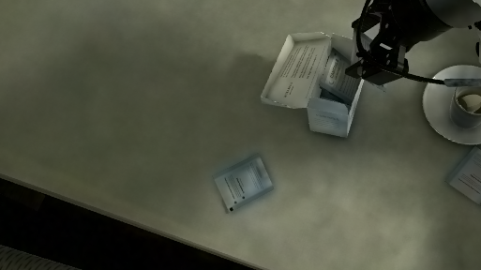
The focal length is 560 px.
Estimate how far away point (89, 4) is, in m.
1.038
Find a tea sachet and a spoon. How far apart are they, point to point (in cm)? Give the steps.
Tea sachet: at (237, 192), depth ~ 88.4 cm
Spoon: at (473, 104), depth ~ 86.8 cm
Offset in the image plane ~ 39.1 cm
Depth offset = 88.4 - 86.8 = 1.6 cm
Total distance = sqrt(offset in the image plane**2 + depth offset**2) = sqrt(39.1**2 + 1.6**2) = 39.1 cm
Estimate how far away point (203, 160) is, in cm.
91.2
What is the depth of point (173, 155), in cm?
92.0
